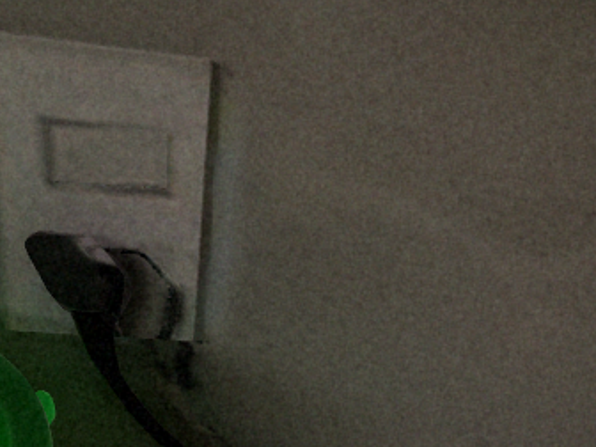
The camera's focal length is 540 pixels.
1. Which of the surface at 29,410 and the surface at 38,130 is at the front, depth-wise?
The surface at 29,410.
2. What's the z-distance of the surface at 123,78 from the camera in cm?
19 centimetres.
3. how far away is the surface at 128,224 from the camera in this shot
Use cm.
21 centimetres.
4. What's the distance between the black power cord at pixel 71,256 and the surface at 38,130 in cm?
5 centimetres.
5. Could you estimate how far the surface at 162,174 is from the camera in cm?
20 centimetres.
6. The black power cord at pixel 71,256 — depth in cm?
19 centimetres.
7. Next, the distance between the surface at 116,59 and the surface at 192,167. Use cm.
4 centimetres.
